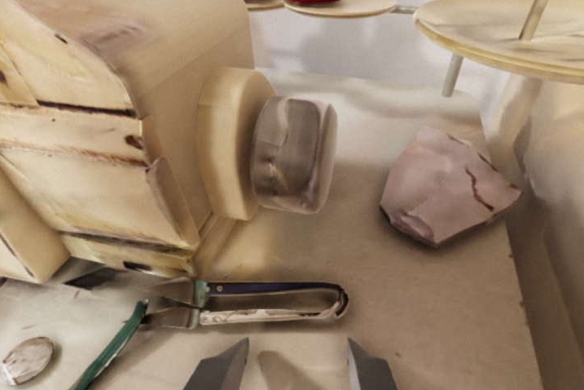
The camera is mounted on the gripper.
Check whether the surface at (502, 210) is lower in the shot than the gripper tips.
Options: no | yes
no
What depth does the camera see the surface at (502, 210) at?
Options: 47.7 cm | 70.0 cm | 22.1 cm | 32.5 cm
22.1 cm
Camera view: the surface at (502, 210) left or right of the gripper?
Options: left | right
right
